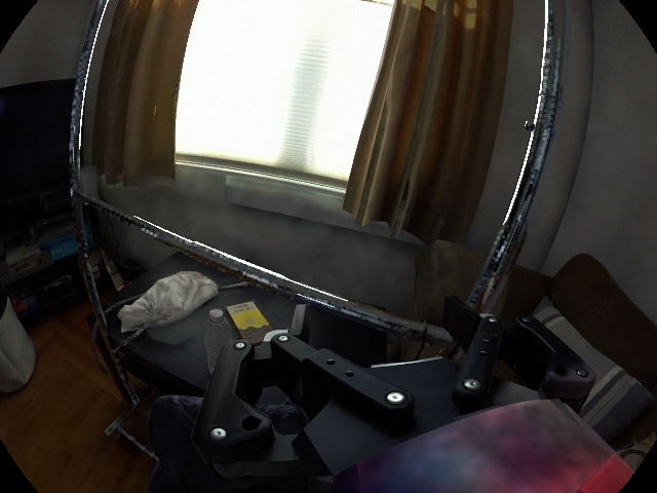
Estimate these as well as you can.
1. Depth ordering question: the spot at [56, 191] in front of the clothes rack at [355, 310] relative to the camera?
No
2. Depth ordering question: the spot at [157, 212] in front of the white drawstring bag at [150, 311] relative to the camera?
No
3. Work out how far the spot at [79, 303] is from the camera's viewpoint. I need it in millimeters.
About 1032 mm
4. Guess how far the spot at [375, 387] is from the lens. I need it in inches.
About 2.7 in
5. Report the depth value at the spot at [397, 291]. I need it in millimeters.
About 1330 mm
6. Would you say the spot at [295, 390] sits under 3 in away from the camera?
No
